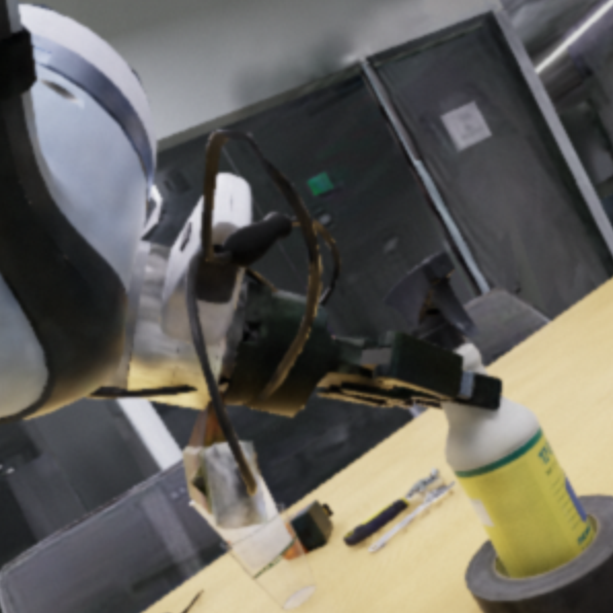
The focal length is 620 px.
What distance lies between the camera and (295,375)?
35.1cm

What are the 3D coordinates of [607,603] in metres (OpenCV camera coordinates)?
(0.187, 0.183, 0.336)

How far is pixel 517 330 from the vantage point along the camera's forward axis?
1632 millimetres

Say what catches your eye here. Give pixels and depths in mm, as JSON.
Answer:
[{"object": "dark grey tape roll", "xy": [562, 599], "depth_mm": 339}, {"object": "spray bottle", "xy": [484, 445], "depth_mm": 381}]

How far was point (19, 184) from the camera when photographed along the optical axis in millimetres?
184

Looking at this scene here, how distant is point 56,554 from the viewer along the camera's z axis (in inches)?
46.34

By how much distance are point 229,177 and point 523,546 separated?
291 mm

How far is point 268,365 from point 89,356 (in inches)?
5.51

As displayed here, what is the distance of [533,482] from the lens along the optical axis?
1.231 ft

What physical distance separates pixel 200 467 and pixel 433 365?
140 millimetres

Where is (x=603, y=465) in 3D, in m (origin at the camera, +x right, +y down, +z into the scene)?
(0.305, 0.165, 0.585)

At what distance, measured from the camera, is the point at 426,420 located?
50.21 inches

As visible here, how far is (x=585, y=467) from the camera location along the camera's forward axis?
23.81 inches

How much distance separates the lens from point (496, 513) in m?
0.383
